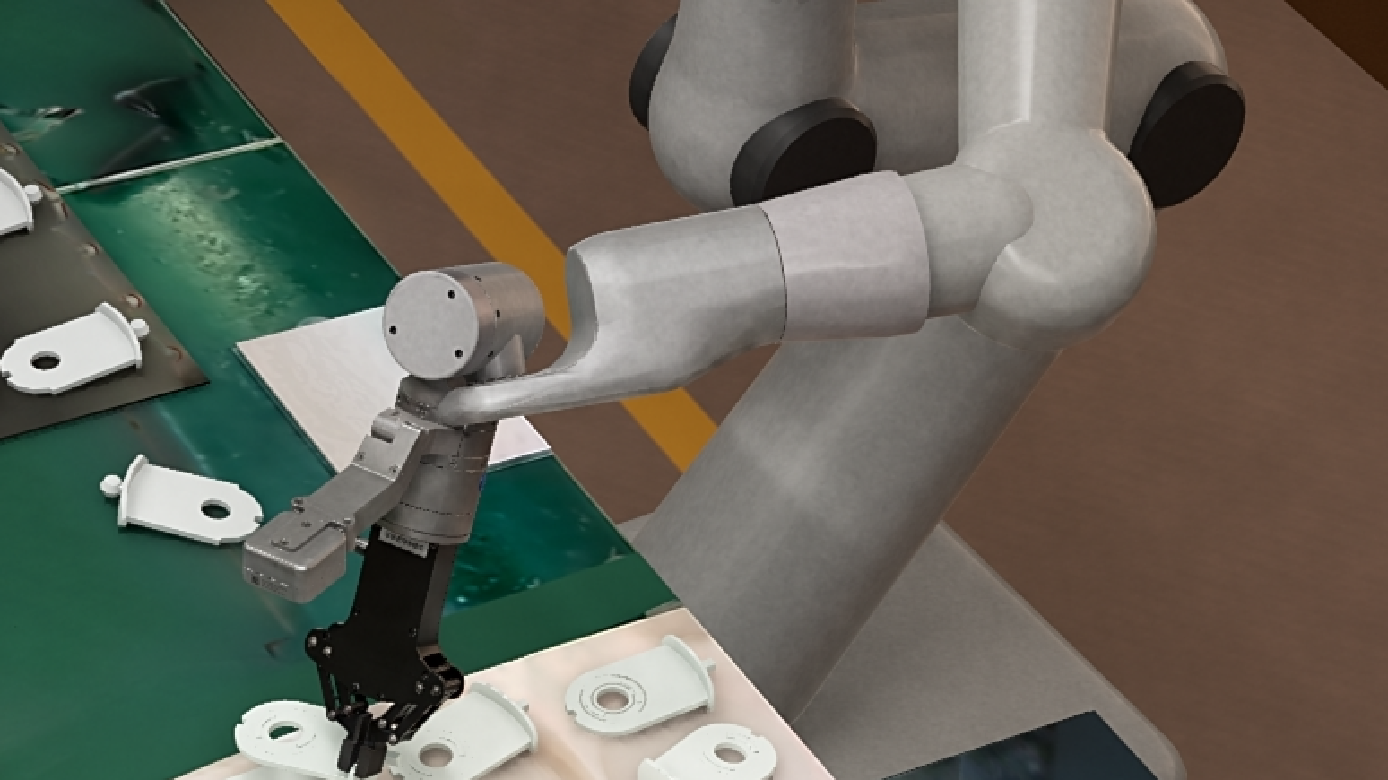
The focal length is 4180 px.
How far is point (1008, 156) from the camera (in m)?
2.320
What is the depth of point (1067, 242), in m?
2.312
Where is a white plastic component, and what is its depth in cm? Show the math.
Pixel: (158, 492)
Edge pixels: (100, 485), (261, 515)
Apparent size = √((261 - 100)² + (515 - 485)²) = 164 px
Real size ≈ 10.0 cm
Depth = focal length × real size / apparent size = 4180 × 10.0 / 164 = 254.9 cm
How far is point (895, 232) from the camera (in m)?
2.280
